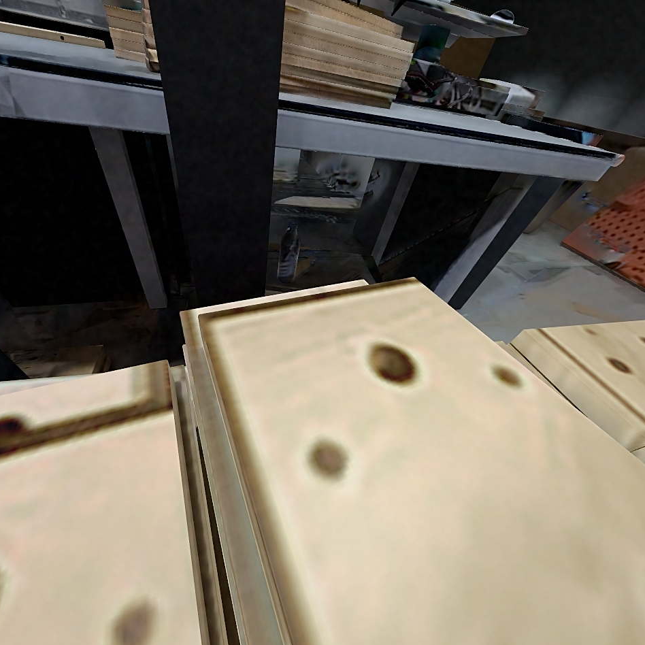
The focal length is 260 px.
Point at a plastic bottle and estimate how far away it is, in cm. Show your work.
Location: (290, 260)
Edge pixels: (283, 283), (292, 229)
Apparent size = sqrt((292 - 283)^2 + (283 - 229)^2) = 55 px
True size: about 19.7 cm
Distance = focal length * true size / apparent size = 260 * 19.7 / 55 = 93.1 cm
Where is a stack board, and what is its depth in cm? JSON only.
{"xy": [354, 11], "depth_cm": 56.1}
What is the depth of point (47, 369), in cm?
88.7
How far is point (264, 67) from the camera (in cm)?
32.0
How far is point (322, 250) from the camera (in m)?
1.173
